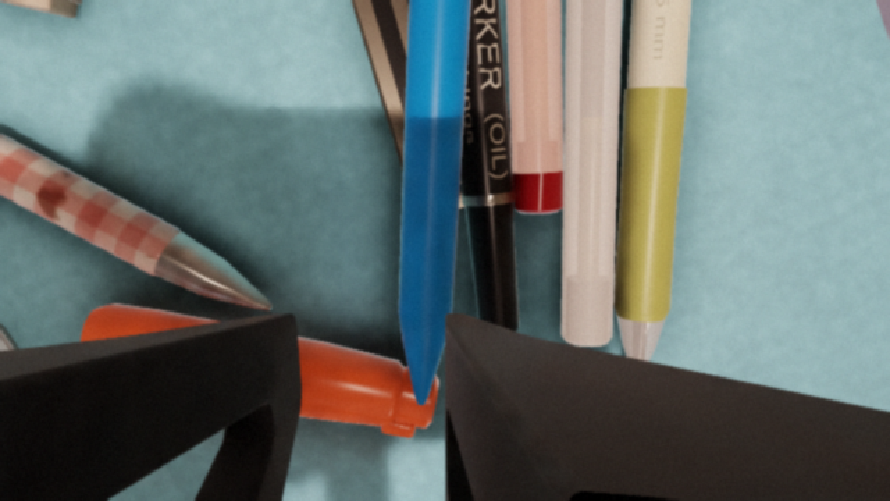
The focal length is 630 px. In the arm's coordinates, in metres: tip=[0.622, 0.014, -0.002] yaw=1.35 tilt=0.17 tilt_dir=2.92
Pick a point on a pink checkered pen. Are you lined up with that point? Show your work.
Pink checkered pen: pixel (18, 162)
Where the gripper would land: (396, 286)
Gap right in the image ≈ -0.071 m
Gap up in the image ≈ 0.027 m
Image right, in the arm's axes = (cos(yaw), sin(yaw)) = (cos(1.35), sin(1.35)) = (0.219, 0.976)
Image up, in the arm's axes = (-sin(yaw), cos(yaw)) = (-0.976, 0.219)
Move = gap right × image right + gap up × image up = -0.071 × (0.219, 0.976) + 0.027 × (-0.976, 0.219) = (-0.042, -0.063) m
Target = tip + move = (0.622, 0.014) + (-0.042, -0.063) = (0.580, -0.049) m
Distance to move = √((-0.042)² + (-0.063)²) = 0.076 m
Lined up (within 0.02 m)? 0.076 ≥ 0.02, so no
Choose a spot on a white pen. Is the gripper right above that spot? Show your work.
White pen: pixel (594, 230)
Where the gripper would land: (396, 286)
Gap right in the image ≈ 0.040 m
Gap up in the image ≈ 0.014 m
Image right, in the arm's axes = (cos(yaw), sin(yaw)) = (cos(1.35), sin(1.35)) = (0.219, 0.976)
Image up, in the arm's axes = (-sin(yaw), cos(yaw)) = (-0.976, 0.219)
Move = gap right × image right + gap up × image up = 0.040 × (0.219, 0.976) + 0.014 × (-0.976, 0.219) = (-0.005, 0.042) m
Target = tip + move = (0.622, 0.014) + (-0.005, 0.042) = (0.617, 0.056) m
Distance to move = √((-0.005)² + 0.042²) = 0.042 m
Lined up (within 0.02 m)? 0.042 ≥ 0.02, so no
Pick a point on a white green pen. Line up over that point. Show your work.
White green pen: pixel (645, 124)
Where the gripper would land: (396, 286)
Gap right in the image ≈ 0.048 m
Gap up in the image ≈ 0.034 m
Image right, in the arm's axes = (cos(yaw), sin(yaw)) = (cos(1.35), sin(1.35)) = (0.219, 0.976)
Image up, in the arm's axes = (-sin(yaw), cos(yaw)) = (-0.976, 0.219)
Move = gap right × image right + gap up × image up = 0.048 × (0.219, 0.976) + 0.034 × (-0.976, 0.219) = (-0.023, 0.054) m
Target = tip + move = (0.622, 0.014) + (-0.023, 0.054) = (0.599, 0.068) m
Distance to move = √((-0.023)² + 0.054²) = 0.059 m
Lined up before the move (within 0.02 m)? 0.059 ≥ 0.02, so no
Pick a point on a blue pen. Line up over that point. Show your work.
Blue pen: pixel (437, 152)
Where the gripper would land: (396, 286)
Gap right in the image ≈ 0.009 m
Gap up in the image ≈ 0.029 m
Image right, in the arm's axes = (cos(yaw), sin(yaw)) = (cos(1.35), sin(1.35)) = (0.219, 0.976)
Image up, in the arm's axes = (-sin(yaw), cos(yaw)) = (-0.976, 0.219)
Move = gap right × image right + gap up × image up = 0.009 × (0.219, 0.976) + 0.029 × (-0.976, 0.219) = (-0.026, 0.015) m
Target = tip + move = (0.622, 0.014) + (-0.026, 0.015) = (0.596, 0.029) m
Distance to move = √((-0.026)² + 0.015²) = 0.030 m
Lined up before the move (within 0.02 m)? 0.030 ≥ 0.02, so no
